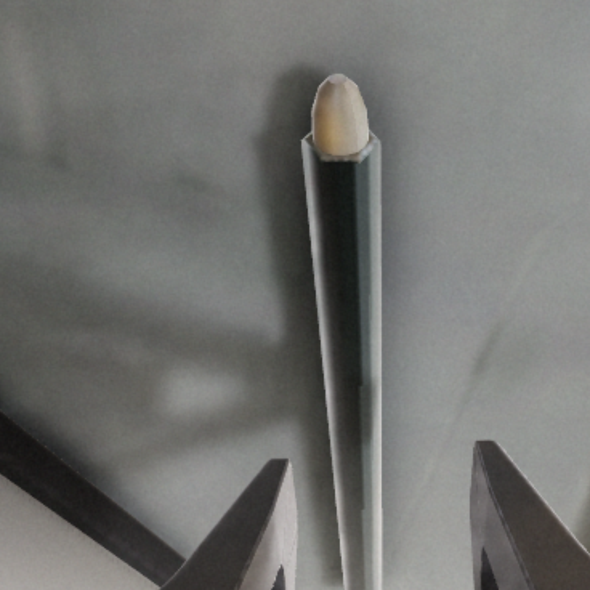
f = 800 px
Given the gripper's current pointing direction, how far ahead of the fingertips is the dark pencil at (350,254)? 0.6cm.
How far do I shift left or right to line up with the dark pencil at (350,254)? Left: 0.4cm.
The distance from the gripper fingertips to the spot at (93,440) is what? 6.3cm.
Work out how far left or right the spot at (114,454) is from the claw. Left: 5.1cm.
